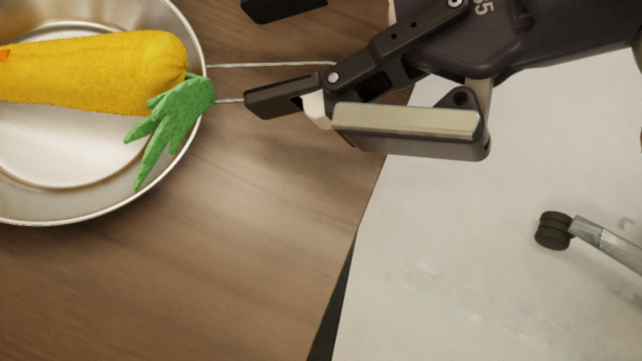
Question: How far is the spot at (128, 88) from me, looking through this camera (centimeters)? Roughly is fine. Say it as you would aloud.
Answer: Twenty-six centimetres

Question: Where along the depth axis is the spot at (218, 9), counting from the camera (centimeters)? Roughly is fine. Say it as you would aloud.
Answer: Thirty-three centimetres

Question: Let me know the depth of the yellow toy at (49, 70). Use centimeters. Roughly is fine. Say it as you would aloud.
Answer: Twenty-six centimetres

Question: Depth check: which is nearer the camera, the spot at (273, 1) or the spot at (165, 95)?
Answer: The spot at (165, 95)

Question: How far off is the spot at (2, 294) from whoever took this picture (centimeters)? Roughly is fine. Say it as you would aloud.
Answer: Twenty-seven centimetres

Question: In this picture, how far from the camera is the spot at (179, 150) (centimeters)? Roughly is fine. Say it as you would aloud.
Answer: Twenty-seven centimetres

